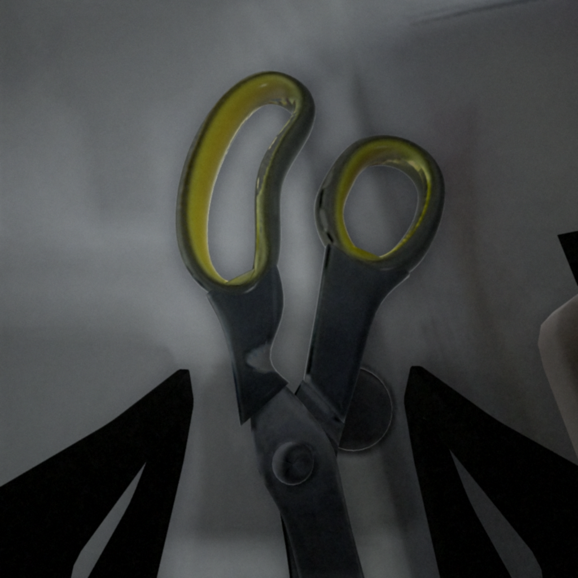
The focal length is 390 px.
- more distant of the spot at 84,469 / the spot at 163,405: spot at 163,405
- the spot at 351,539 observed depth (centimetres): 11.1
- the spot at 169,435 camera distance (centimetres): 10.5
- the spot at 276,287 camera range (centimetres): 12.4
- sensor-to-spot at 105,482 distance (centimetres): 6.7
